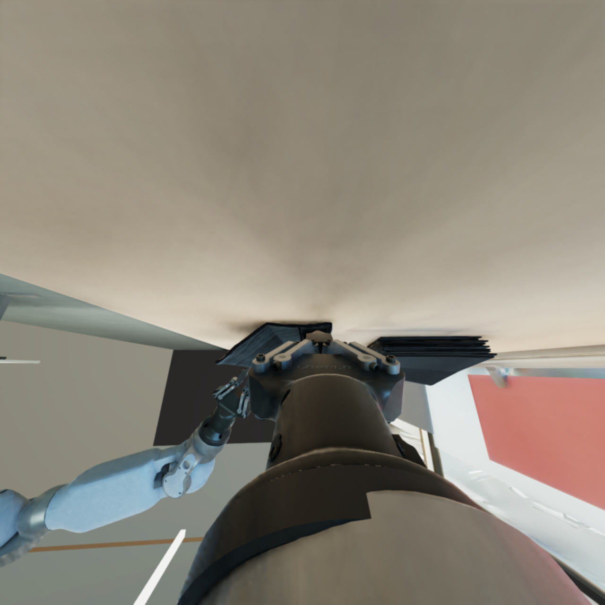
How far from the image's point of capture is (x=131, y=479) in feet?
1.315

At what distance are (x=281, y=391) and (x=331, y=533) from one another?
73 millimetres

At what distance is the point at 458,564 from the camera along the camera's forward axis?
2.4cm

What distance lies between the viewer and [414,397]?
1.174 metres

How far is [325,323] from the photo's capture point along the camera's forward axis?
23.1cm

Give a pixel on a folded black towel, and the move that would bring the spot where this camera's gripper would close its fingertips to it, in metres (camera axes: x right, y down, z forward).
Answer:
(471, 341), offset (0.268, 0.032, 0.095)

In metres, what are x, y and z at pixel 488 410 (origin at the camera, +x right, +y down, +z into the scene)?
(0.716, 0.413, 0.744)

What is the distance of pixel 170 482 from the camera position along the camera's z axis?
1.319 feet

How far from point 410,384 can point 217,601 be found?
1450 mm

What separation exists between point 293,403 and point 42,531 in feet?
2.288

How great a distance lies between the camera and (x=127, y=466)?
416 millimetres

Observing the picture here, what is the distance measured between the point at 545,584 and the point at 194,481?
594mm

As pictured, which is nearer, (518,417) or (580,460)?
(580,460)

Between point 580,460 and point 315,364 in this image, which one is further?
point 580,460

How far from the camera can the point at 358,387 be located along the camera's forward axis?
0.083 m

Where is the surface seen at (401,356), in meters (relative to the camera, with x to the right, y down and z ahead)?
(0.175, 0.095, 0.341)

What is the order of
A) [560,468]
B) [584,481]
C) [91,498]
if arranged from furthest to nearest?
[560,468] > [584,481] > [91,498]

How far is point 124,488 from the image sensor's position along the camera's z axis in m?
0.397
